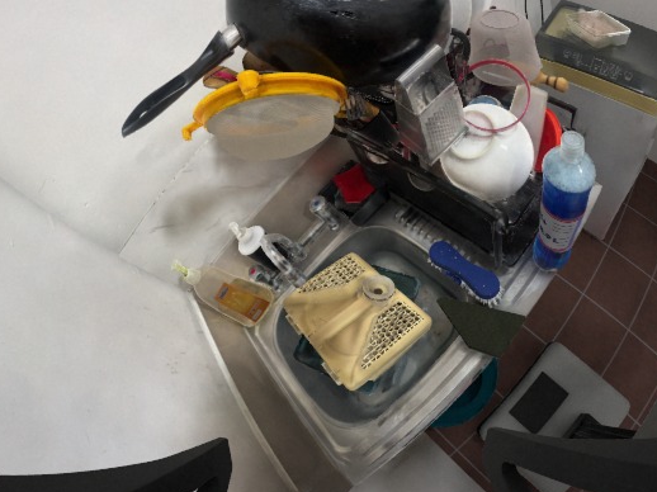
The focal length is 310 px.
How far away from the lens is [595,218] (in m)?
1.02

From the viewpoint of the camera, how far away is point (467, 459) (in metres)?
0.99

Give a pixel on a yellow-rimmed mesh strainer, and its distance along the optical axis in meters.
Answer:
(283,102), 0.269 meters

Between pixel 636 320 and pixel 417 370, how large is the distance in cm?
121.4

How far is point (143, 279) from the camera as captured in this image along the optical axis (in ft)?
1.77

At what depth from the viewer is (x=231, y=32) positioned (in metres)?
0.27

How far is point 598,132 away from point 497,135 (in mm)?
826

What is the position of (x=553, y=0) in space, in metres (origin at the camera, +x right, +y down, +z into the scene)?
(1.144, -1.244, 0.897)

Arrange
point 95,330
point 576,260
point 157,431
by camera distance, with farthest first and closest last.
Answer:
1. point 576,260
2. point 95,330
3. point 157,431

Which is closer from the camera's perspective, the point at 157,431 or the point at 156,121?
the point at 157,431

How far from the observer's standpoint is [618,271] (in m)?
0.99

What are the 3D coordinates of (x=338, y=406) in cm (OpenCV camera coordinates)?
(2.1, 35.8, 62.2)

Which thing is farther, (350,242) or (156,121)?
(350,242)

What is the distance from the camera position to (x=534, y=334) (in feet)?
3.64

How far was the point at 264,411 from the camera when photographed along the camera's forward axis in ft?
1.61

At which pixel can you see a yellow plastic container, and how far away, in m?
(331, 329), 0.558 m

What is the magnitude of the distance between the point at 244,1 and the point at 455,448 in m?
1.52

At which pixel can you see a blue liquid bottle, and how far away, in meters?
(577, 183), 0.270 meters

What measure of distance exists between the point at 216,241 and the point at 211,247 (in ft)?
0.06

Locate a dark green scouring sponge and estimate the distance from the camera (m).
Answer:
[491, 335], 0.457 m

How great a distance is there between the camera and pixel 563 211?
317mm
